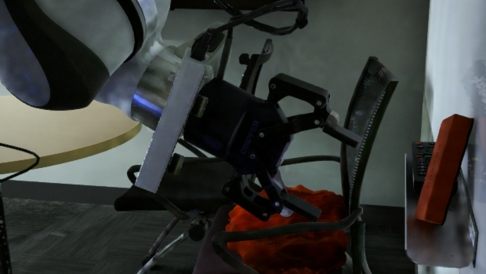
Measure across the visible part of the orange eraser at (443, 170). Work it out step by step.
True size ≈ 11.0 cm
Edges: (428, 222), (460, 114)
Size in the image = sqrt((460 - 428)^2 + (222 - 114)^2) = 113 px
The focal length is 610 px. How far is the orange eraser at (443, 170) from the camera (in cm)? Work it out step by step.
Depth = focal length * true size / size in the image = 610 * 11.0 / 113 = 59.4 cm
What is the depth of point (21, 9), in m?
0.46
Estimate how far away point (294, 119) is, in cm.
60.9
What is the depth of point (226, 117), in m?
0.60
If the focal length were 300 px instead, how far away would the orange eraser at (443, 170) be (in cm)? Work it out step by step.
Depth = focal length * true size / size in the image = 300 * 11.0 / 113 = 29.2 cm
